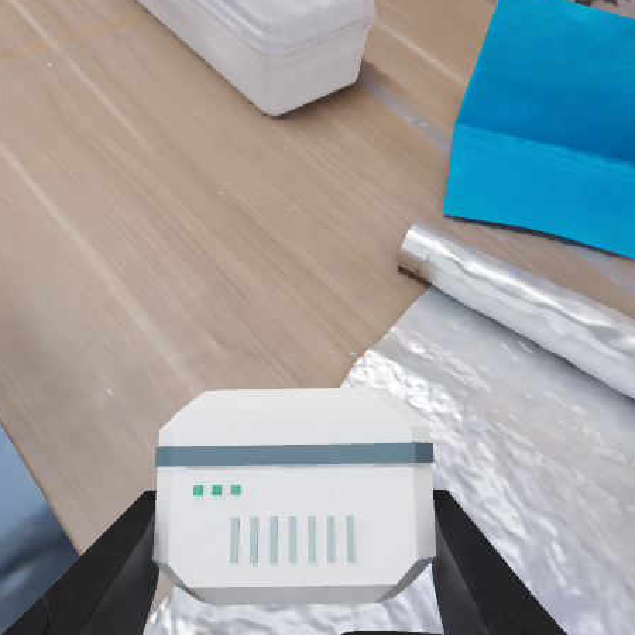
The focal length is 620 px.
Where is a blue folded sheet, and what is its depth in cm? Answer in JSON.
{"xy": [603, 110], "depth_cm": 60.3}
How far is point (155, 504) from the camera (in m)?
0.134
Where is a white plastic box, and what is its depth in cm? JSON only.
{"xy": [247, 3], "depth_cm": 53.6}
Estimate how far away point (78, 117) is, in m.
0.581
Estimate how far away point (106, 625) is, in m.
0.111
